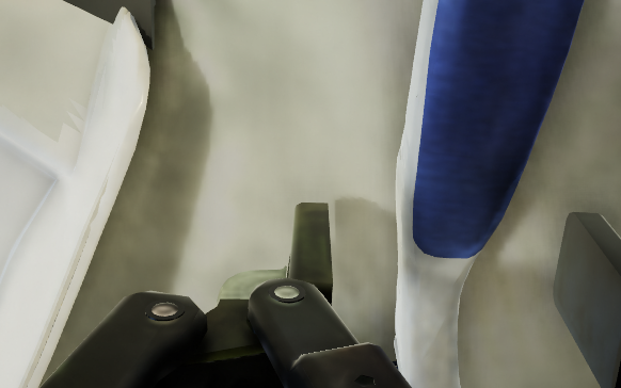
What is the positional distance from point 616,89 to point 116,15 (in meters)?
0.101

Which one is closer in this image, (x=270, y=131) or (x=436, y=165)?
(x=436, y=165)

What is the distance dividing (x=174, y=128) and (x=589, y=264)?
91 mm

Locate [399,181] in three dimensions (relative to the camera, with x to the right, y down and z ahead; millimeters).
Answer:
(18, -2, 160)

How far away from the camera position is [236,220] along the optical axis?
0.615 feet

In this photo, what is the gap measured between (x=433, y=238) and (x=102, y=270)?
0.089 meters

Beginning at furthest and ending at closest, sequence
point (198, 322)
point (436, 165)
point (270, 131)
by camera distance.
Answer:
point (270, 131) → point (436, 165) → point (198, 322)

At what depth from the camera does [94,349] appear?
10.7 cm

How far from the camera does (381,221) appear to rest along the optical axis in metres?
0.183

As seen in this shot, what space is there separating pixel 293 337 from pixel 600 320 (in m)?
0.065

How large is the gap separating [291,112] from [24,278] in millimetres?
75

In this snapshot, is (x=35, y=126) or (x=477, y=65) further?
(x=35, y=126)

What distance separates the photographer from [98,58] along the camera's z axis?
16.0cm

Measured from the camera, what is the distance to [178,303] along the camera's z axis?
0.119 m

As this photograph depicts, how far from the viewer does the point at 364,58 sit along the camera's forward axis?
0.164m

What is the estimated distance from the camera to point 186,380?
116mm

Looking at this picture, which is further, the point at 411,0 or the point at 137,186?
the point at 137,186

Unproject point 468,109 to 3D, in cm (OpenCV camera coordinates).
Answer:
(2.8, -1.5, 14.1)

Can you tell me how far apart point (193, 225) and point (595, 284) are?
0.091m

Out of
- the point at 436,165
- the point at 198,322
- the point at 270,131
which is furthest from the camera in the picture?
the point at 270,131

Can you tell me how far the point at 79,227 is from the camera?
0.162 metres

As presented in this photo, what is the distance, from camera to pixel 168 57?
16.8 centimetres

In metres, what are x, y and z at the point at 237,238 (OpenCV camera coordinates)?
(-0.017, 0.011, 0.190)
